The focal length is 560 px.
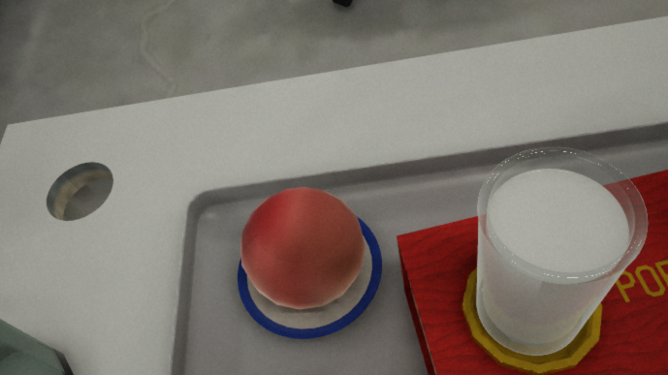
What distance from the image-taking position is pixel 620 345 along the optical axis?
0.259 metres

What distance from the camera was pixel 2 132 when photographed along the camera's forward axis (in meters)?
1.664

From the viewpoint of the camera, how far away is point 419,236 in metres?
0.306

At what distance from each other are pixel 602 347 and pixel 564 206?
0.295ft

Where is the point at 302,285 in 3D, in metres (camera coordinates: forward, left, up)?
(0.320, 0.018, -0.056)

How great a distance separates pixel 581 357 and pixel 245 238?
0.625 feet

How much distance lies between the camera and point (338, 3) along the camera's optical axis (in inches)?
67.28

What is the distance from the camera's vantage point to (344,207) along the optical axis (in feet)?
1.134

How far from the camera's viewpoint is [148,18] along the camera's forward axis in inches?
73.31

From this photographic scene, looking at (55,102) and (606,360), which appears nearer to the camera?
(606,360)

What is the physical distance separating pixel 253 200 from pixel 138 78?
143.4 cm

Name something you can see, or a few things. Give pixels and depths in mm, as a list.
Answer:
- red sphere [293, 263]: 317 mm

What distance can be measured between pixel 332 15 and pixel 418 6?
26.3 centimetres

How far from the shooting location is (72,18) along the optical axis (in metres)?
1.935

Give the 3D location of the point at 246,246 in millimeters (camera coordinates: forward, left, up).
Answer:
(334, 52, -36)

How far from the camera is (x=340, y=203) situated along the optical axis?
0.348m

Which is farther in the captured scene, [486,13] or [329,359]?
[486,13]

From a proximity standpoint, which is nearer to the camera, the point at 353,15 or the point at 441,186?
the point at 441,186
